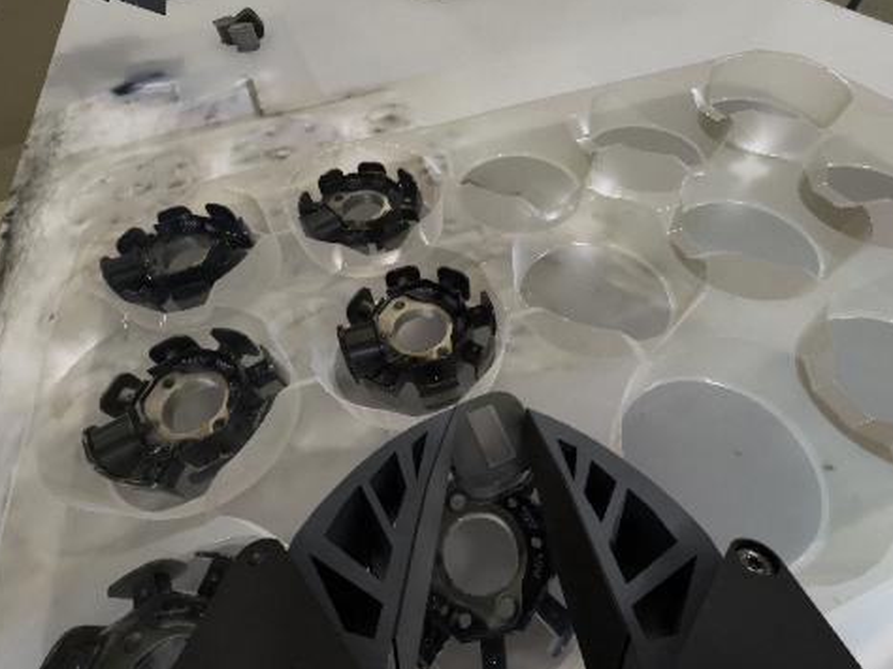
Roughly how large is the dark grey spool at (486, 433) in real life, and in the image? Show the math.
Real size: about 3.3 cm
Endpoints: (481, 396), (495, 499)
Size in pixels = sqrt((495 - 481)^2 + (499 - 396)^2) = 104 px
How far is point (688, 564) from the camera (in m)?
0.072
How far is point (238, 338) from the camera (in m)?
0.221
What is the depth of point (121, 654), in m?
0.146
